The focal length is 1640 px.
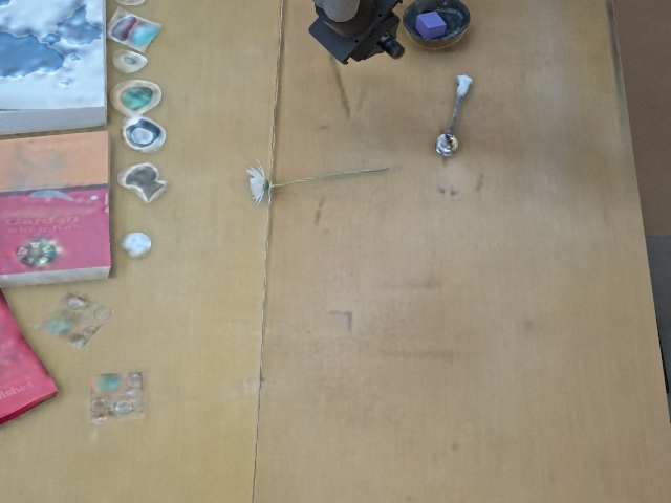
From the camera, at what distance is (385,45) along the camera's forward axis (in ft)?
6.486

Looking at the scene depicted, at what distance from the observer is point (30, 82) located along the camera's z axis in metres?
2.092

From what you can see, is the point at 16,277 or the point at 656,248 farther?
the point at 656,248

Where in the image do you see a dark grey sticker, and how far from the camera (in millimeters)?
(138, 178), 2028 millimeters

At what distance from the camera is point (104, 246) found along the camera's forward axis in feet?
6.344

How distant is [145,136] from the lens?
6.801 ft

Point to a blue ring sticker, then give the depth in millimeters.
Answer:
(142, 138), 2071 millimeters

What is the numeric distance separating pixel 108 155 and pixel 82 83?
0.115 metres

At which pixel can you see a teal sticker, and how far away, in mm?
(135, 102), 2113 mm

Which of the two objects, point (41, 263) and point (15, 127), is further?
point (15, 127)

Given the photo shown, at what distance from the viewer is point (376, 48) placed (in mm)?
1934

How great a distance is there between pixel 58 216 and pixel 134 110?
0.209 m

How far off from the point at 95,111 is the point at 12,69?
0.436 feet

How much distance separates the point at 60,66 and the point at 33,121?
89 mm

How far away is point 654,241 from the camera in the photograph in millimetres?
2672

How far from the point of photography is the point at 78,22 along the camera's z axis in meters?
2.164

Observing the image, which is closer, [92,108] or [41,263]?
[41,263]

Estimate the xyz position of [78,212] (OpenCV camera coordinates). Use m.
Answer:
(-0.310, -0.047, 1.970)

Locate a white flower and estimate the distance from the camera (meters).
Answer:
(259, 182), 1.971 meters

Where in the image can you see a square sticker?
(130, 31)

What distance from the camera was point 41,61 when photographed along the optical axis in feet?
6.949

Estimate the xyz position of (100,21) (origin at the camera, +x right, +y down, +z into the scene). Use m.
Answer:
(-0.311, -0.304, 2.165)
